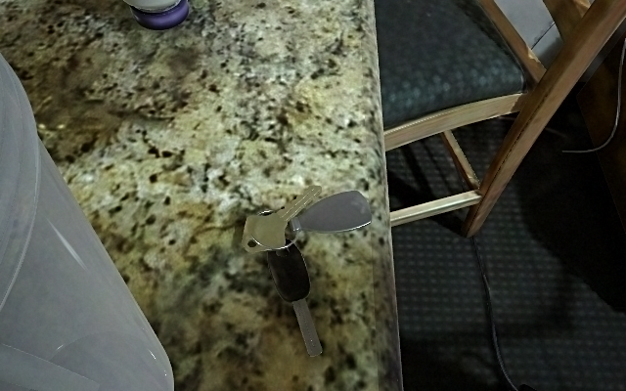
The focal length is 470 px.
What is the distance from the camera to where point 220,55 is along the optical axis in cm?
32.3

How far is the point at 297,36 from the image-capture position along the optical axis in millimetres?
335

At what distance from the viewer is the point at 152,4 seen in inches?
12.07

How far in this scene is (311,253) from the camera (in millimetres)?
250

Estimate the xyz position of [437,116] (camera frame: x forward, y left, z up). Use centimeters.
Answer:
(80.5, -21.4, 13.5)

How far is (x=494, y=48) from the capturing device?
32.46 inches

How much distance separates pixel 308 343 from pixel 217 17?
24.3 centimetres

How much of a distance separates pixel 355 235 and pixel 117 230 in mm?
129

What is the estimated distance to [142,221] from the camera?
257 millimetres

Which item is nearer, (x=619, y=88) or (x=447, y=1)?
(x=447, y=1)

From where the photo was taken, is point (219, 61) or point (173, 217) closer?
point (173, 217)

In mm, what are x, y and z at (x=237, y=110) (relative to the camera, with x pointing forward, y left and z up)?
(298, 48, 54)

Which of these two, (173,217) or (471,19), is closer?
(173,217)

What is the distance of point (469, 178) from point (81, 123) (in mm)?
1054

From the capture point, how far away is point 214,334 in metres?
0.227

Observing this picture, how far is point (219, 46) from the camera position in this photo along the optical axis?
32.7 cm

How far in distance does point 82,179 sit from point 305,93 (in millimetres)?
145
